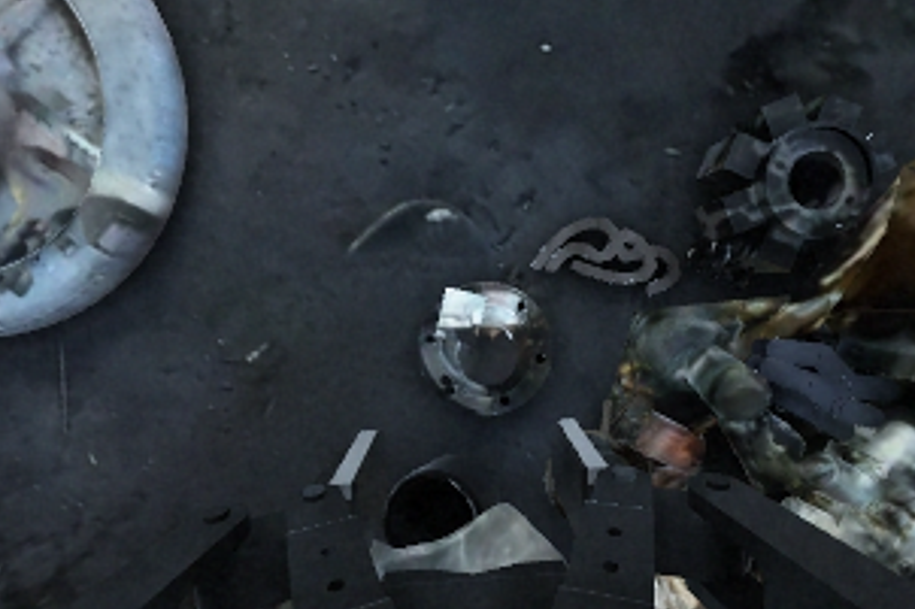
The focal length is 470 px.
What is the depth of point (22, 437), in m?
0.250
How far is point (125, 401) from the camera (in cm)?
25.0
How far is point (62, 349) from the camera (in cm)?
24.7
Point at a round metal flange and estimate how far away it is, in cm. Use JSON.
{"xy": [465, 328], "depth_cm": 20.8}
